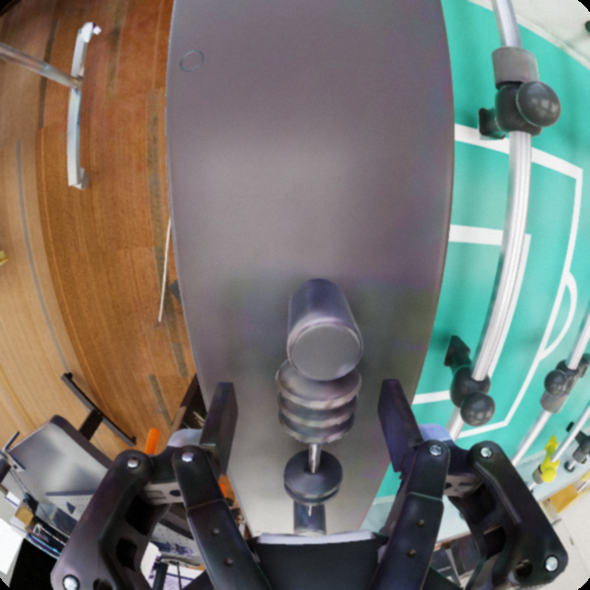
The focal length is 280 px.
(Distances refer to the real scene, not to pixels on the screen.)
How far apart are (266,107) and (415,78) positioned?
0.060 meters

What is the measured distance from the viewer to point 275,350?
12.7cm

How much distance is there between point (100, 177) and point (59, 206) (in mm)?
272

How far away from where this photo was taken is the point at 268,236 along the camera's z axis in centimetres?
10.7

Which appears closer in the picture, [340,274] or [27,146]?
[340,274]

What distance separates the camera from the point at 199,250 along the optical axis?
10.9 cm

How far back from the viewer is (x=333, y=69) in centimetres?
8.1

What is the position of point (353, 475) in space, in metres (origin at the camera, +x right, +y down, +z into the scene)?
(0.041, 0.128, 0.169)

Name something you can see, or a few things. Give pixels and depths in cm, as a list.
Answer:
- score counter beads [328,484]: 12.4 cm
- foosball rod [514,97]: 9.9 cm

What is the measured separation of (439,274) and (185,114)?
0.404 ft

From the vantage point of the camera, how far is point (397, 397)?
10.3 cm

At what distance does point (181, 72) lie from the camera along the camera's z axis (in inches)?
3.15

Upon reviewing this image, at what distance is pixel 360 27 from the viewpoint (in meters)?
0.072

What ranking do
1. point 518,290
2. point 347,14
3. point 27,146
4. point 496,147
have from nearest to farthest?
point 347,14 → point 496,147 → point 518,290 → point 27,146

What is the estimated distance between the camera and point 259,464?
0.163 meters

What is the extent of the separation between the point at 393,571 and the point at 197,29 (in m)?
0.182

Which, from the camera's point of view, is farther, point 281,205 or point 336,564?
point 281,205

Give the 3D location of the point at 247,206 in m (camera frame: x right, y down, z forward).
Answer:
(-0.018, -0.033, 0.102)
